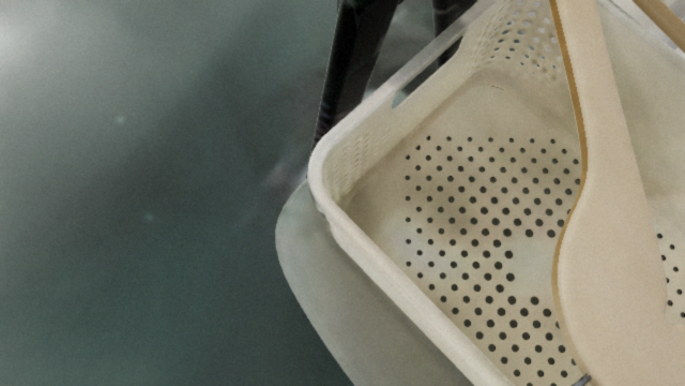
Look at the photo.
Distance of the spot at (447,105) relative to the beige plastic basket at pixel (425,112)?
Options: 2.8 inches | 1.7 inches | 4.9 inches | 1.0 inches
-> 1.7 inches
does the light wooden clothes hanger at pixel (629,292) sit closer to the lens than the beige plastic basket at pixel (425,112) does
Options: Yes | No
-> Yes
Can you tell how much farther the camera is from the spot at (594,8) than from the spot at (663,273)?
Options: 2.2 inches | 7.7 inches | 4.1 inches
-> 2.2 inches
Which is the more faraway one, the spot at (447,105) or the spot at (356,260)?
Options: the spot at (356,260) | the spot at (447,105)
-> the spot at (447,105)
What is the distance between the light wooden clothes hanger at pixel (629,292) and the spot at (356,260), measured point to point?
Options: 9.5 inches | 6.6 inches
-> 9.5 inches
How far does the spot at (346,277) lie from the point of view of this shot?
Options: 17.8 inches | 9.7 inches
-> 17.8 inches
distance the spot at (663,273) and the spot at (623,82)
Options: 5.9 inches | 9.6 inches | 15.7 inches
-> 9.6 inches
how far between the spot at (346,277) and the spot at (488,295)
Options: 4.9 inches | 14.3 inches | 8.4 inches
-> 4.9 inches
